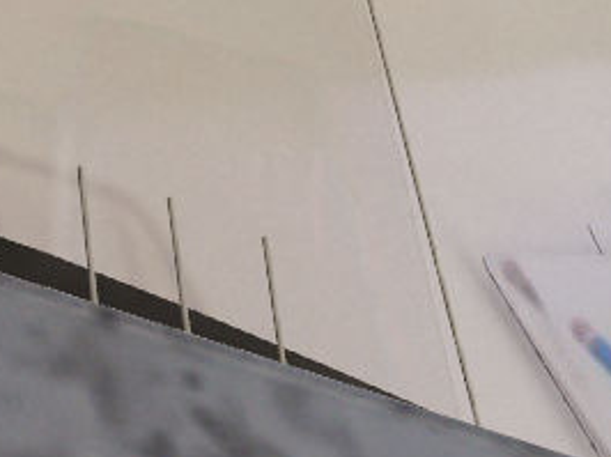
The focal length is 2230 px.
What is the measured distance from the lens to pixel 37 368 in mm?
290

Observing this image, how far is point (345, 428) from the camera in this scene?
1.059 ft

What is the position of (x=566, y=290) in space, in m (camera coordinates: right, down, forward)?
(0.067, 0.016, 0.577)

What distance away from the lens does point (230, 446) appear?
0.30m

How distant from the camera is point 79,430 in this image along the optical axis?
0.941 ft

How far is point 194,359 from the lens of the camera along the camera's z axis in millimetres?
312

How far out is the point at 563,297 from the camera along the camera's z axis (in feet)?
1.88

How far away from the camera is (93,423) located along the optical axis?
0.29 metres

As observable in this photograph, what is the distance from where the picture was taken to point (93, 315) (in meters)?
0.30

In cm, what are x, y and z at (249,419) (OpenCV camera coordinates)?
(-0.8, 2.7, 31.0)

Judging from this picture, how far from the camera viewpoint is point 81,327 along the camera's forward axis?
0.988ft
